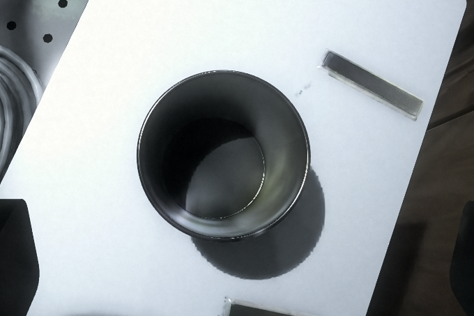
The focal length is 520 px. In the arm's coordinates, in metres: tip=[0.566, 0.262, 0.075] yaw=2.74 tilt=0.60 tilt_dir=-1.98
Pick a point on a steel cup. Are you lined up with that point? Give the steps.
Steel cup: at (235, 189)
Where the gripper would land if lowered straight down: (218, 211)
Offset right in the picture ≈ 0.009 m
Offset up in the picture ≈ 0.012 m
Picture right, in the arm's axes = (cos(yaw), sin(yaw)) = (cos(2.74), sin(2.74)) = (-0.920, 0.391)
Picture up, in the arm's axes = (-sin(yaw), cos(yaw)) = (-0.391, -0.920)
Move = offset right × picture right + offset up × picture up = 0.009 × (-0.920, 0.391) + 0.012 × (-0.391, -0.920) = (-0.013, -0.008) m
Goal = tip + move = (0.566, 0.262) + (-0.013, -0.008) = (0.553, 0.254) m
Distance to move = √((-0.013)² + (-0.008)²) = 0.015 m
Lined up (within 0.02 m)? 0.015 < 0.02, so yes
